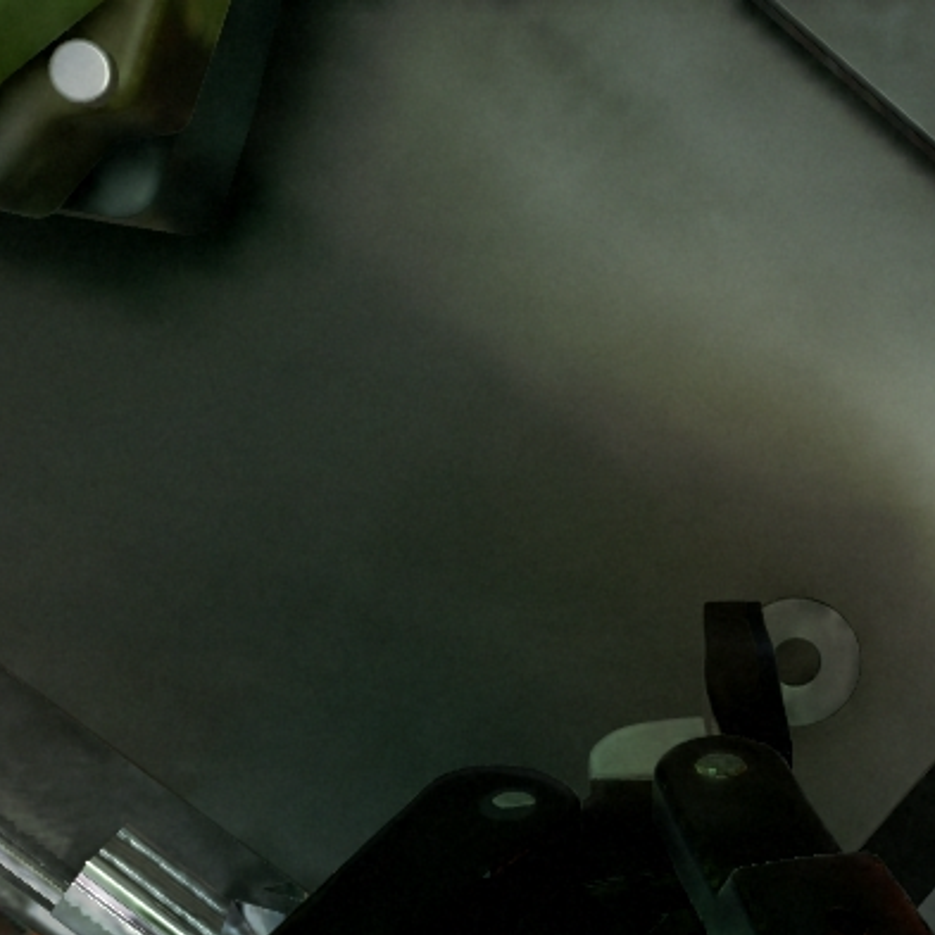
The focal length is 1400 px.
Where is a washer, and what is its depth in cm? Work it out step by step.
Pixel: (838, 648)
Opposite edges: (803, 597), (831, 715)
Apparent span = √((831 − 803)² + (715 − 597)²) = 121 px
Actual span ≈ 1.8 cm
Distance = focal length × actual span / apparent span = 1400 × 1.8 / 121 = 20.8 cm
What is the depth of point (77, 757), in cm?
108.0
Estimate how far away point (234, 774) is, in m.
0.214
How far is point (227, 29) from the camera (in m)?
0.184
